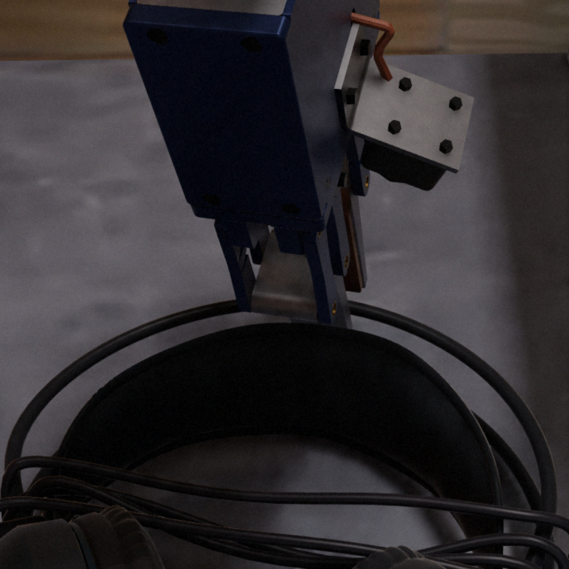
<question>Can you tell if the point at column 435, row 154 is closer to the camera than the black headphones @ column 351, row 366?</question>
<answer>Yes.</answer>
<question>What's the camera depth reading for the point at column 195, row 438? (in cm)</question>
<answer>43.9</answer>
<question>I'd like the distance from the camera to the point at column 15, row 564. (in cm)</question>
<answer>30.3</answer>
